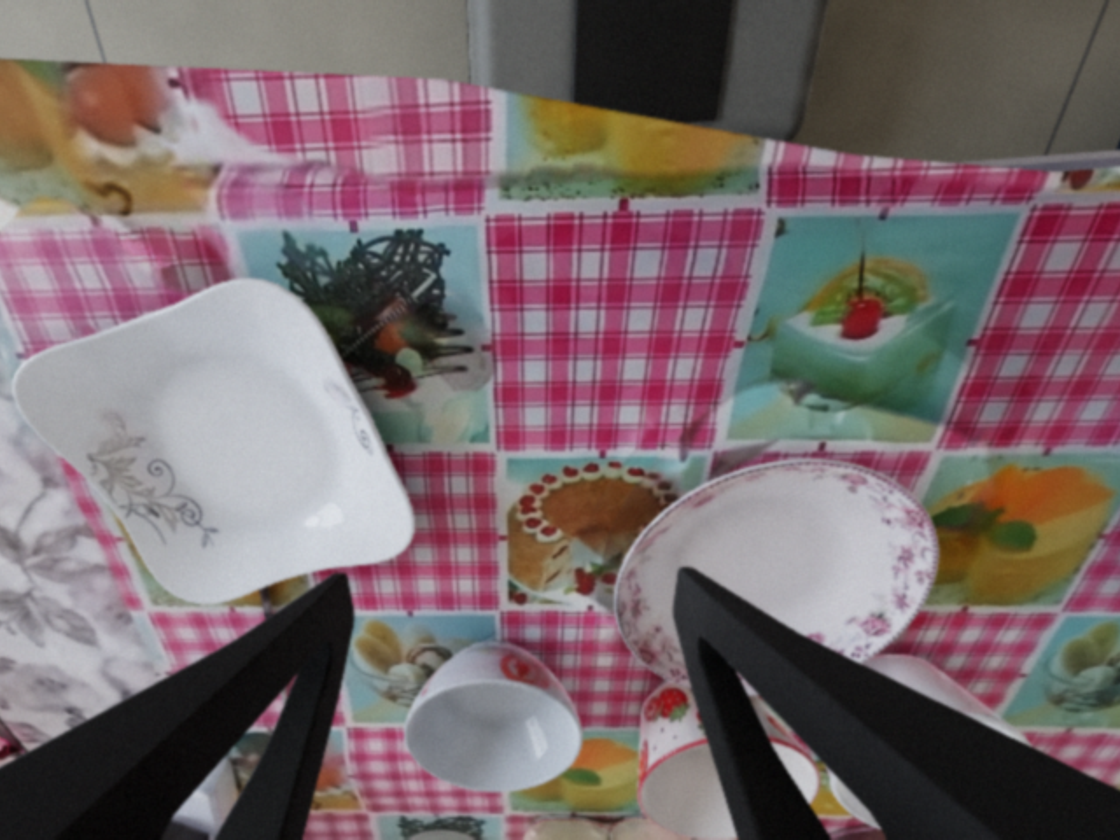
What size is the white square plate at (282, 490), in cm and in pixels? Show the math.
Physical size ≈ 16.9 cm
Opposite edges: (158, 310), (264, 586)
Size in pixels = √((264 - 158)² + (586 - 310)²) = 296 px
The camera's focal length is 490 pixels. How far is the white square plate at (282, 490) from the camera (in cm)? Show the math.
Distance from the camera = focal length × physical size / size in pixels = 490 × 16.9 / 296 = 28.0 cm
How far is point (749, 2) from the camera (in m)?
0.628
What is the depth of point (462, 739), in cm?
36.0
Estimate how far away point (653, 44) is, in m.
0.643
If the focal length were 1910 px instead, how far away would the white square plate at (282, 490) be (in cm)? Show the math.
Distance from the camera = focal length × physical size / size in pixels = 1910 × 16.9 / 296 = 109.1 cm
